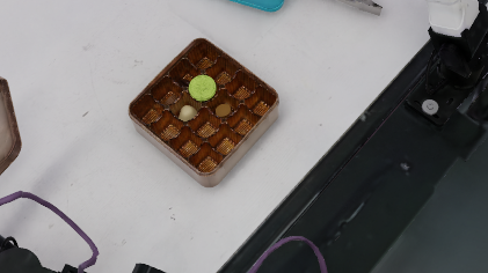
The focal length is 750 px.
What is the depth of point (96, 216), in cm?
118.0
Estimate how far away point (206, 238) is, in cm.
115.2
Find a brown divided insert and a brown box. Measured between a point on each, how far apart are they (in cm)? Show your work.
Brown divided insert: at (208, 130), depth ~ 123.1 cm
Brown box: at (215, 178), depth ~ 116.1 cm
Difference across the image ~ 7.0 cm
Depth difference = 123.1 - 116.1 = 7.0 cm
Straight-line distance = sqrt(difference across the image**2 + depth difference**2) = sqrt(7.0**2 + 7.0**2) = 9.9 cm
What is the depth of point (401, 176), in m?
1.176
